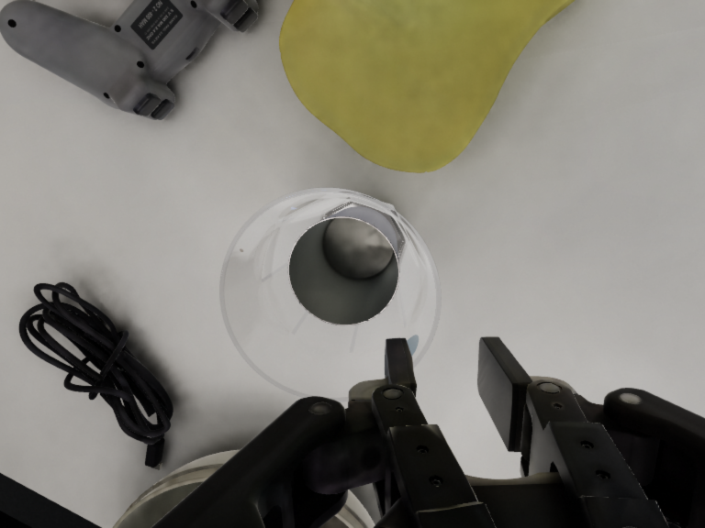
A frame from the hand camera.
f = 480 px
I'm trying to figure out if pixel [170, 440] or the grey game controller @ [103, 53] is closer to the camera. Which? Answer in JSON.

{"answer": "grey game controller @ [103, 53]"}

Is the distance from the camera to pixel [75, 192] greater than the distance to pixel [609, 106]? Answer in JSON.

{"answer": true}

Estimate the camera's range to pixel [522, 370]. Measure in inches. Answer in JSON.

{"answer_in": 5.5}

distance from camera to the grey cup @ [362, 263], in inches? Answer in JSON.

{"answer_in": 13.3}

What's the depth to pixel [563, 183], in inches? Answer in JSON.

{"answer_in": 12.6}

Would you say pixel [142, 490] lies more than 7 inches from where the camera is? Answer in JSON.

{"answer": true}

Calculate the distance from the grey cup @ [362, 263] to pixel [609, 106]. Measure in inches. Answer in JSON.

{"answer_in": 7.7}

